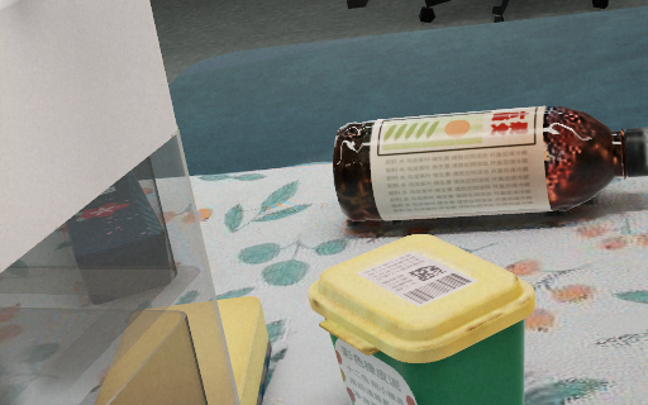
**Question:** If you measured from the camera, would the spot at pixel column 43, row 72 or the brown bottle at pixel column 524, row 153 be closer?
**Answer:** spot at pixel column 43, row 72

**Question:** the depth at the spot at pixel column 433, row 255? [millimeters] Number only.
**Answer:** 543

**Question:** Quick one: the spot at pixel column 646, row 47 nearer the lens than the spot at pixel column 490, row 304?
**Answer:** no

**Question:** Depth difference? the spot at pixel column 348, row 379 vs. the spot at pixel column 28, row 79. [millimeters] Number only.
**Answer:** 223

**Question:** What is the direct line distance between the brown bottle at pixel column 524, row 153 and the spot at pixel column 43, row 72? [millimeters] Number only.
**Answer:** 429

**Question:** What is the depth value of the spot at pixel column 309, row 317? [millimeters] Number only.
**Answer:** 670

